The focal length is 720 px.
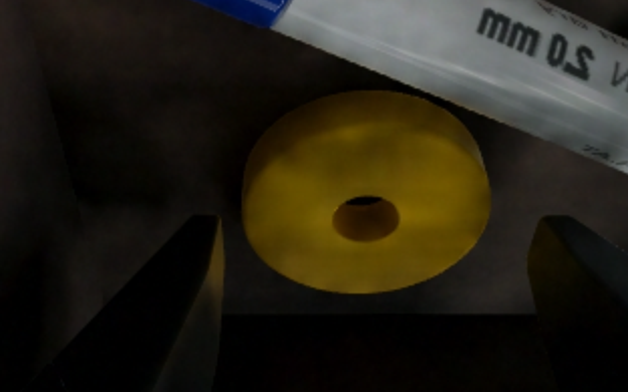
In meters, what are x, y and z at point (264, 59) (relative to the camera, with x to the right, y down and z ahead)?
(-0.007, -0.018, 0.095)

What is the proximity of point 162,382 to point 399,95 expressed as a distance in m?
0.050

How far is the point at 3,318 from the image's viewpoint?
0.084m

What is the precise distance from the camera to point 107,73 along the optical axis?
9.6 cm

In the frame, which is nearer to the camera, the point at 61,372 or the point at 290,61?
the point at 61,372

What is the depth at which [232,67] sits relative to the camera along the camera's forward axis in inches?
3.76

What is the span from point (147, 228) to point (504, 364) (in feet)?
0.218

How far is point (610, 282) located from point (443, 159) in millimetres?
26

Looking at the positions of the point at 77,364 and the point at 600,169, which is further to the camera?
the point at 600,169

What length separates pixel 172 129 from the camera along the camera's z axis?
10.3 centimetres

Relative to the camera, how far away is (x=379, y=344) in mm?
131

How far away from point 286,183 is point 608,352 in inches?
1.77

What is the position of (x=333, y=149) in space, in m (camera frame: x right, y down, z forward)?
(0.002, -0.006, 0.096)

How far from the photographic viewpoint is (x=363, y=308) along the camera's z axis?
0.134 meters

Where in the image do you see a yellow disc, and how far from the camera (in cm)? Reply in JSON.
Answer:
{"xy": [335, 133], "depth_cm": 9.4}

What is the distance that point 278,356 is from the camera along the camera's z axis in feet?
0.423

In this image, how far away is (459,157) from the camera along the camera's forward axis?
0.098m
